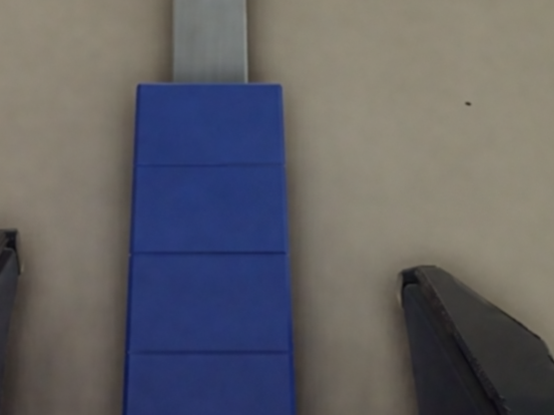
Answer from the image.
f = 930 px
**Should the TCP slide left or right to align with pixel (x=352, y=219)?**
Right

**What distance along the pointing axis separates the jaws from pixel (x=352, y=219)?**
About 1.2 centimetres

